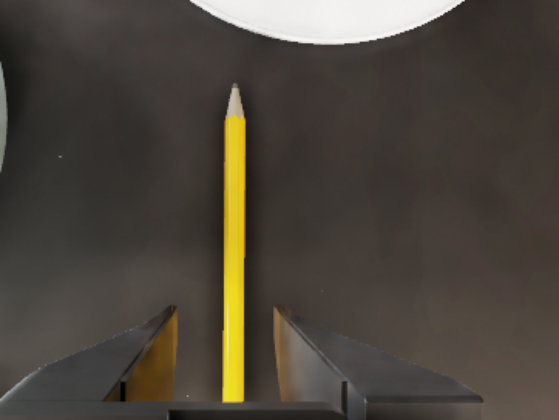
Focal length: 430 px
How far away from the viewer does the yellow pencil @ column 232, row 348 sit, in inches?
6.5 in from the camera.
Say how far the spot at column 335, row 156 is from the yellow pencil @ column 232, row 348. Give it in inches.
About 3.4 in, straight-line.
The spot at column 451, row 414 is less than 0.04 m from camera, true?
No
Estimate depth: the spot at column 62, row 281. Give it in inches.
6.4 in.
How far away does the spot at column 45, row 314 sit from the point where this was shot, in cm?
About 16.1 cm.
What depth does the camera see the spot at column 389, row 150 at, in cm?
Around 18.7 cm.
